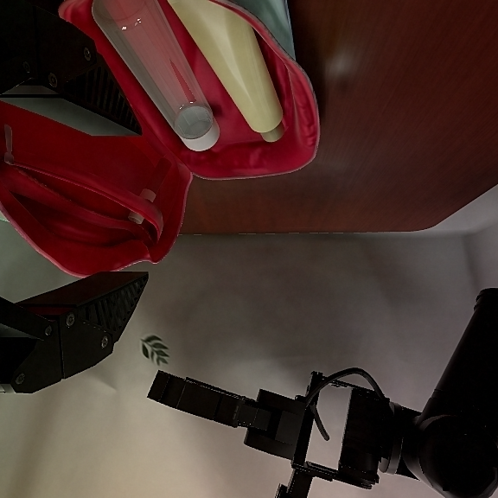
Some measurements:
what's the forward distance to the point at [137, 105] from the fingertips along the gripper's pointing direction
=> Approximately 8.7 cm.
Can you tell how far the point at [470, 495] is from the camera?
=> Approximately 31.7 cm.
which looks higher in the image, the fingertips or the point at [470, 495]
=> The fingertips.
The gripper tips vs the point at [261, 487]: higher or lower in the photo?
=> Higher.
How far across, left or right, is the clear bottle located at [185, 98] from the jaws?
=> Right: 1.8 cm.
